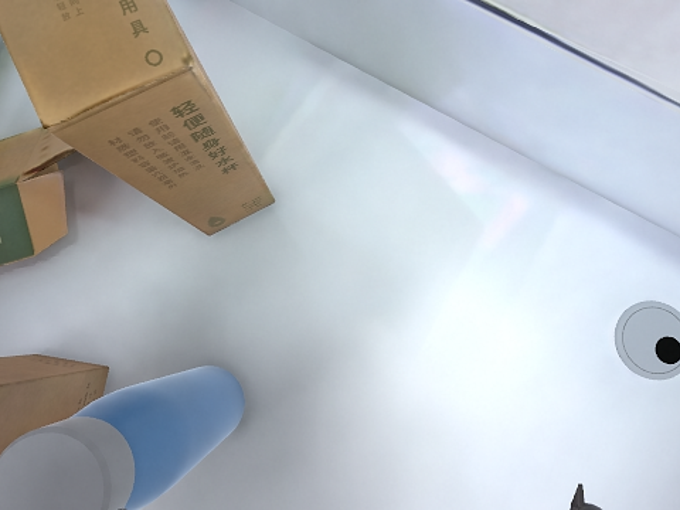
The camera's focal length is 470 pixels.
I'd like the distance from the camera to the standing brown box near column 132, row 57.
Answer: 17.8 centimetres
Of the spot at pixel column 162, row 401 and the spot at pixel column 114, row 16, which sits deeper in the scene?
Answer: the spot at pixel column 162, row 401
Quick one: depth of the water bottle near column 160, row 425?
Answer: 21.0 centimetres
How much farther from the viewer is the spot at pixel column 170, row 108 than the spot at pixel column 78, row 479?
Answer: 3.3 centimetres
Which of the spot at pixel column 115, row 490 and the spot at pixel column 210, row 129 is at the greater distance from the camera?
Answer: the spot at pixel column 210, row 129
